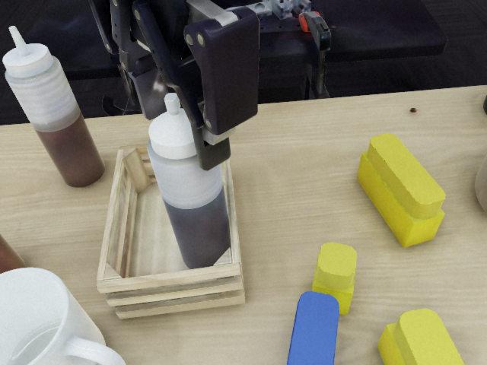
Prompt: open gripper how much for the sauce bottle at [76, 158]? Answer in cm.
Response: approx. 4.7 cm

Prompt: Which lies at the greater depth: the sauce bottle at [76, 158] or the small blue toy block at [323, 315]?
Response: the sauce bottle

Prompt: how big is the yellow toy block at [412, 193] lengthwise
Answer in cm.
Response: approx. 10.5 cm

Prompt: please estimate depth for the small yellow toy block at [338, 271]
Answer in cm.
Response: approx. 30.1 cm

